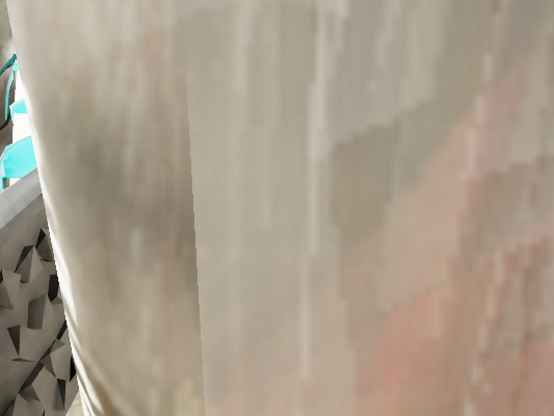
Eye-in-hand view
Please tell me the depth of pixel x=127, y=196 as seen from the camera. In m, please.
0.030 meters.
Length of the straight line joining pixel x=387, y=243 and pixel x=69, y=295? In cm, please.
2.7 centimeters.
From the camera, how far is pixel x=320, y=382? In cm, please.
3.1 centimeters.
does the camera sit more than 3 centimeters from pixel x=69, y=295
Yes.
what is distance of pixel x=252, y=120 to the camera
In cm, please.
2.5 centimeters.
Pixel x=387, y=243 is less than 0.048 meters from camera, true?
Yes.
